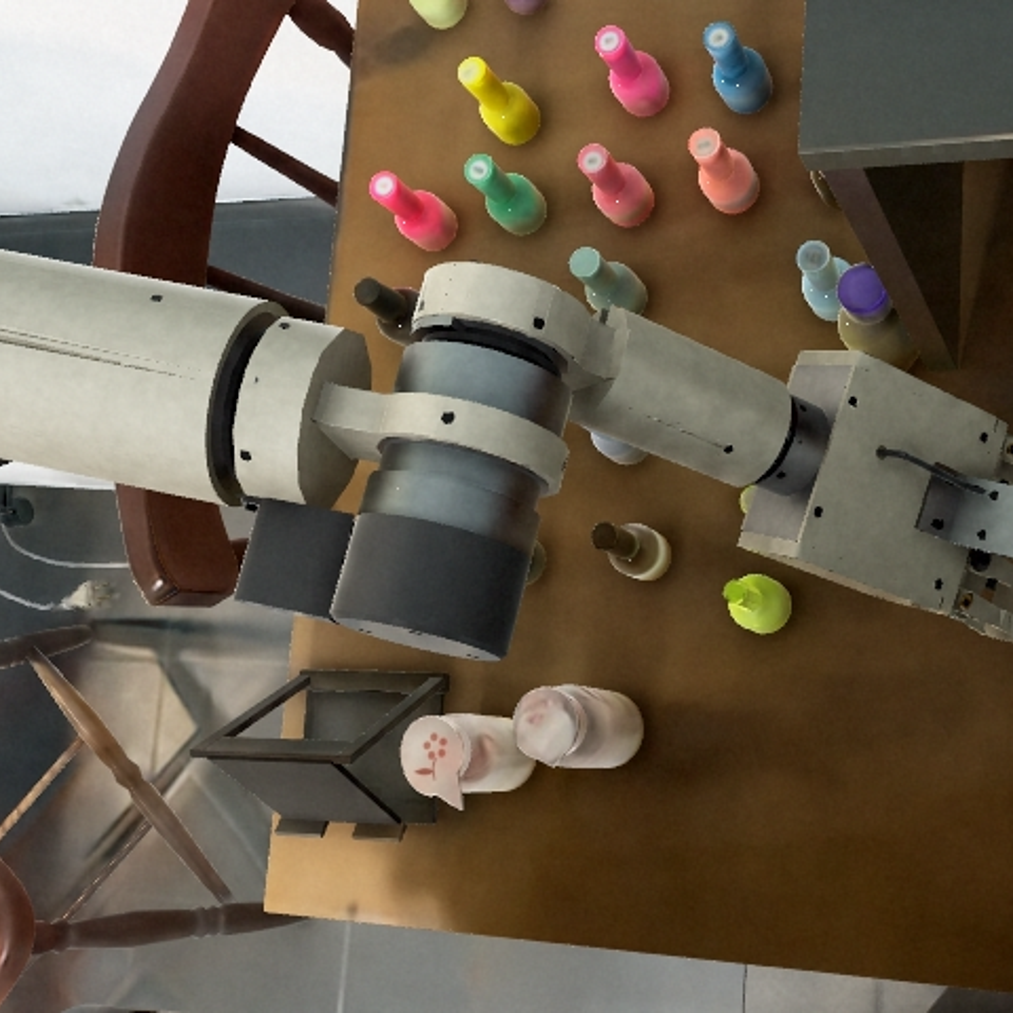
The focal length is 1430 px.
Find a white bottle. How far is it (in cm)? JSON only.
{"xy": [613, 739], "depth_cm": 73.7}
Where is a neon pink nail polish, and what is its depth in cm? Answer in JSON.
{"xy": [431, 222], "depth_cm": 85.1}
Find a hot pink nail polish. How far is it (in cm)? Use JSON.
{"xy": [636, 91], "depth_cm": 82.7}
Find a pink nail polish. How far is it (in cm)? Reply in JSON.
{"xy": [619, 207], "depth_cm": 81.7}
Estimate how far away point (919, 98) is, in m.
0.48
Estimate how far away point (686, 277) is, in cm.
82.8
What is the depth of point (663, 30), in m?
0.86
